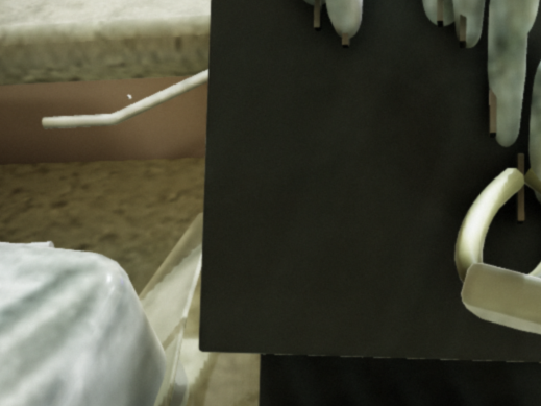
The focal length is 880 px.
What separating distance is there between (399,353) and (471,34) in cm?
10.0

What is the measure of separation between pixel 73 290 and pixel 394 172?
0.160 metres

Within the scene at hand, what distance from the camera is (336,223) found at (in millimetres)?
273

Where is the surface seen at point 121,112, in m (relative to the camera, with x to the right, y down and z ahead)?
(-0.066, -0.040, 0.399)

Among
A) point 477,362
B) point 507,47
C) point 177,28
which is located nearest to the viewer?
point 507,47

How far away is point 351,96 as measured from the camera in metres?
0.278

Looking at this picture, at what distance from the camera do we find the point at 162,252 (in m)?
0.506

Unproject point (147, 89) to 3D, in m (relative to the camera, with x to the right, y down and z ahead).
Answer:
(-0.073, -0.067, 0.537)

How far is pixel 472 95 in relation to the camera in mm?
270

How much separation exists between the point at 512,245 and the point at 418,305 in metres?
0.033

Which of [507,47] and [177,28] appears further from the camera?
[177,28]

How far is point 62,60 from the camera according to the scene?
1.580ft

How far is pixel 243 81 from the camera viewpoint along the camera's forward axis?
28.7cm

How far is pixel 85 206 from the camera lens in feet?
1.791

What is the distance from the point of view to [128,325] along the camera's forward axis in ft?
1.236

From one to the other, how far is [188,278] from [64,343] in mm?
107
